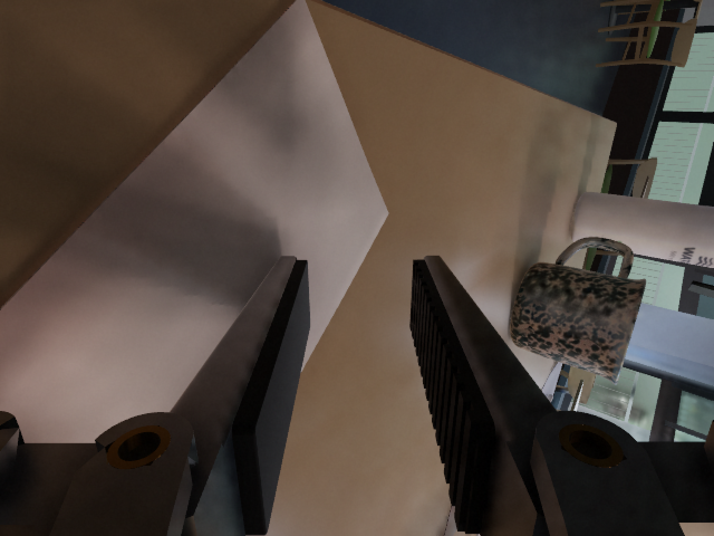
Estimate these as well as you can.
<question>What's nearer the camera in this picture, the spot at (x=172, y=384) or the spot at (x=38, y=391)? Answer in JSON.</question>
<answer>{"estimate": "spot at (x=38, y=391)"}</answer>
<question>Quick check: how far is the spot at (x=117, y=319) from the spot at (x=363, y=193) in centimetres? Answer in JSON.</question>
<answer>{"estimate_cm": 8.3}</answer>
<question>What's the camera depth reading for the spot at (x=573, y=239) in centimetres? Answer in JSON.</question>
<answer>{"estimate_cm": 54.1}</answer>
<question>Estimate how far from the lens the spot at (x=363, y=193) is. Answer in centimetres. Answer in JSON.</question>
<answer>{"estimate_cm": 14.1}</answer>
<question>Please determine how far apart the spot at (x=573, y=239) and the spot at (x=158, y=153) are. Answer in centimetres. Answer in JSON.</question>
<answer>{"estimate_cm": 55.7}</answer>
